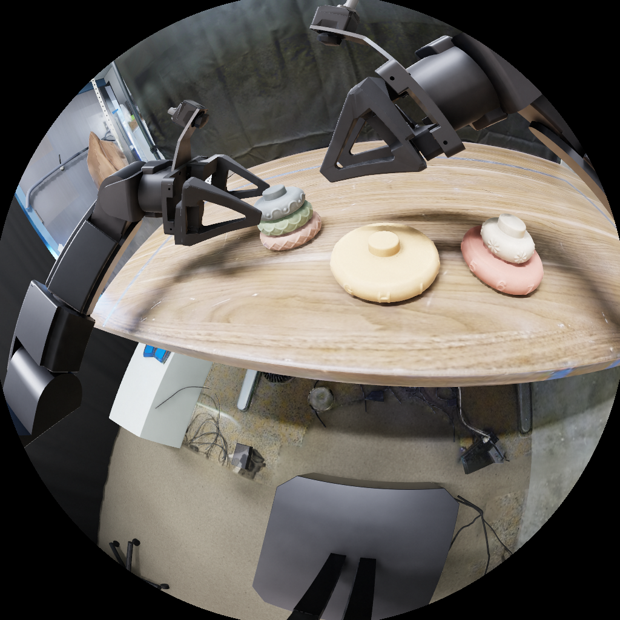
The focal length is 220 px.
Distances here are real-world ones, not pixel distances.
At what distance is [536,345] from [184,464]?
4.759 ft

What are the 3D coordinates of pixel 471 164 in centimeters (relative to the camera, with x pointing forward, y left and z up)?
(29.2, -33.4, 29.9)

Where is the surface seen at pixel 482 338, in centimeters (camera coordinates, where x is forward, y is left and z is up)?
(11.4, -11.5, -1.9)

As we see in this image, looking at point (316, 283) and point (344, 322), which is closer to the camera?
point (344, 322)

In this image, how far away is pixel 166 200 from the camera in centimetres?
15.8

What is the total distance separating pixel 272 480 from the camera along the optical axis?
2.529 feet

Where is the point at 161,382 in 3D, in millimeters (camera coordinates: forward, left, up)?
(906, 767, -373)

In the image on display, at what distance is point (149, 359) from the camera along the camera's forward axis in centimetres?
102.6

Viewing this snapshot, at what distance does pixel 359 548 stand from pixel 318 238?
83.0cm

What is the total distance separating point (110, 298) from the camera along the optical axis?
36.8 cm

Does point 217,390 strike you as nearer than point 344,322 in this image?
No

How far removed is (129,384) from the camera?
0.95 m

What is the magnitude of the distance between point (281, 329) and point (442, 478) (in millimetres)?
966

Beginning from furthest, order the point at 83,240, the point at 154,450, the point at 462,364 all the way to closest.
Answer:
1. the point at 154,450
2. the point at 83,240
3. the point at 462,364

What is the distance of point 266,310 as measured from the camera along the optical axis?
18.5 cm

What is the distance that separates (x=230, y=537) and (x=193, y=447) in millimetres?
549

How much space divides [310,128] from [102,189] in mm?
660

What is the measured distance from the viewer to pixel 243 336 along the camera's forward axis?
0.17 metres

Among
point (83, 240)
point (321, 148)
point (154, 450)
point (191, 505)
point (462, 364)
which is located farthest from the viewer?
point (154, 450)

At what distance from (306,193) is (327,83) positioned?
1.611 feet

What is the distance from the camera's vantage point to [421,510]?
0.40 meters

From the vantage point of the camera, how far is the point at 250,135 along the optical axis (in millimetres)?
582

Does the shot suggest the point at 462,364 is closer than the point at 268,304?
Yes
